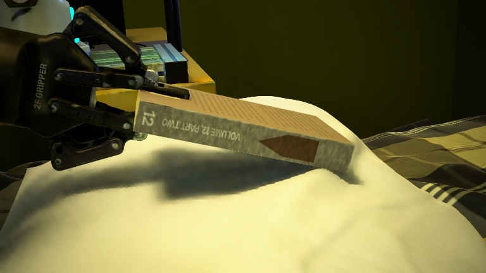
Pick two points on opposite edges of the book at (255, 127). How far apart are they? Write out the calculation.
True size ≈ 17.2 cm
Opposite edges: (136, 104), (354, 147)
Size in pixels = sqrt((354 - 136)^2 + (147 - 104)^2) = 222 px
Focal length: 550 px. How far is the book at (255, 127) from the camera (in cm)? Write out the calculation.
Distance = focal length * true size / size in pixels = 550 * 17.2 / 222 = 42.6 cm
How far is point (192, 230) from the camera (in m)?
0.378
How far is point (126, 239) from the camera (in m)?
0.378
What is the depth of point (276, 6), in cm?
227.5
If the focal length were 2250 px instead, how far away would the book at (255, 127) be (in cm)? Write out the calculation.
Distance = focal length * true size / size in pixels = 2250 * 17.2 / 222 = 174.3 cm
